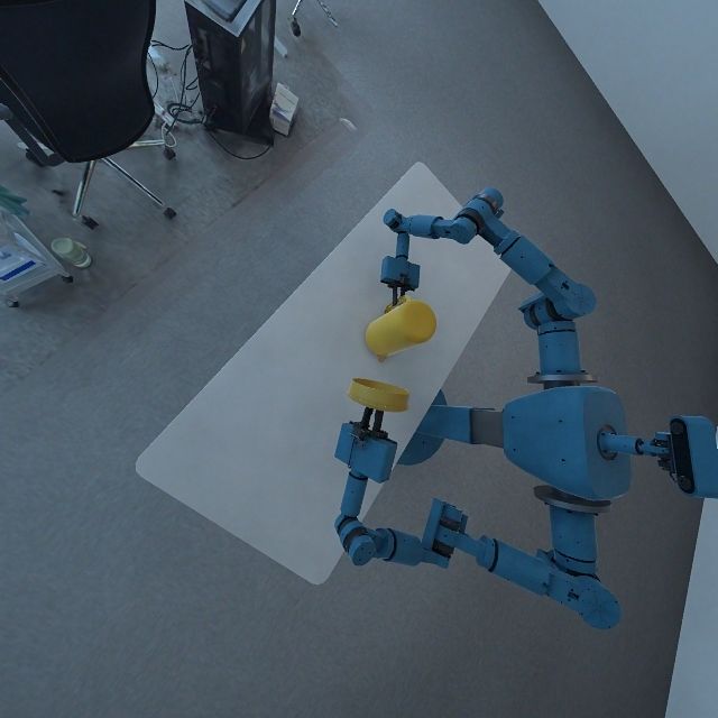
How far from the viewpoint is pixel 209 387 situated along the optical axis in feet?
2.786

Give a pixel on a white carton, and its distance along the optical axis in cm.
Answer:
(285, 99), 180.6 cm

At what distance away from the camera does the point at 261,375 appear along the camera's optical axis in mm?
908

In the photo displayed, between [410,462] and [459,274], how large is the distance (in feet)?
3.453

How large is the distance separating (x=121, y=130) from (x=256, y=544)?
62.28 inches

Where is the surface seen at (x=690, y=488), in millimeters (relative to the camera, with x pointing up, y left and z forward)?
(-253, -648, 533)

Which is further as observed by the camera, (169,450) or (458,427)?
(458,427)

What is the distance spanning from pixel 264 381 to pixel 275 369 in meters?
0.054

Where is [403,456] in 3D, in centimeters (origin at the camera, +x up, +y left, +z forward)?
(-55.6, -25.4, 156.2)

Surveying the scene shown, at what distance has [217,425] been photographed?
2.768ft

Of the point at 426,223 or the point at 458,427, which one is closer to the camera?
the point at 426,223

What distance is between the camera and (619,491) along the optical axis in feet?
2.286

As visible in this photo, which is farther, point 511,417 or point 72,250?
point 72,250

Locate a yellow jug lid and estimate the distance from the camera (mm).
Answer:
(390,395), 571 mm

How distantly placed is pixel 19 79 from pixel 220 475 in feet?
3.807

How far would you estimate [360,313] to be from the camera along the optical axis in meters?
1.065

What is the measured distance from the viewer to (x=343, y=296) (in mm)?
1049

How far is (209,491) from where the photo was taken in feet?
2.674

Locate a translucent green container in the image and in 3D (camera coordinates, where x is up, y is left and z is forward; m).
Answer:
(65,249), at (0.504, 1.351, 1.256)

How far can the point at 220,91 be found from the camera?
148.1 centimetres
